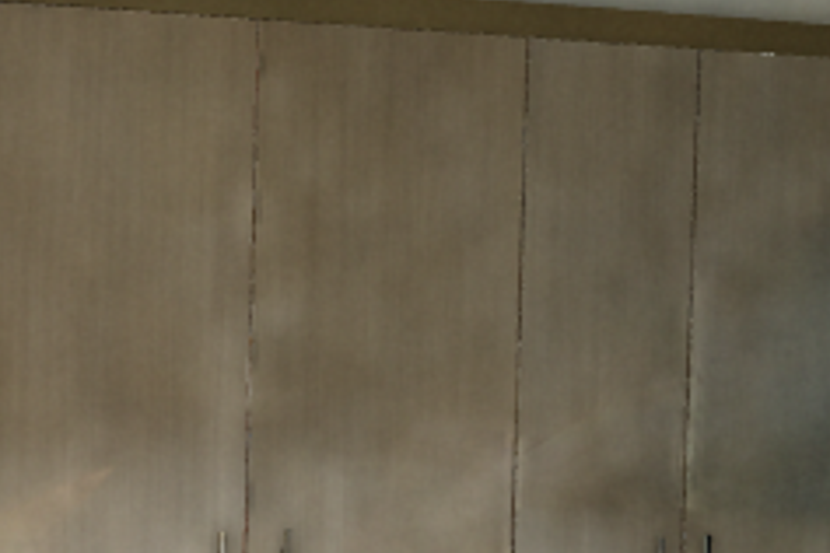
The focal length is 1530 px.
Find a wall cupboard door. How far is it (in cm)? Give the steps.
Pixel: (341, 537)
Edge pixels: (249, 361), (514, 368)
Span in the image = √((514 − 249)² + (368 − 361)²) = 265 px
Physical span ≈ 40.1 cm
Distance = focal length × physical span / span in the image = 1530 × 40.1 / 265 = 231.5 cm
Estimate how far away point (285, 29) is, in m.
2.214
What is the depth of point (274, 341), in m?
2.229
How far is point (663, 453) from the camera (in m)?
2.341
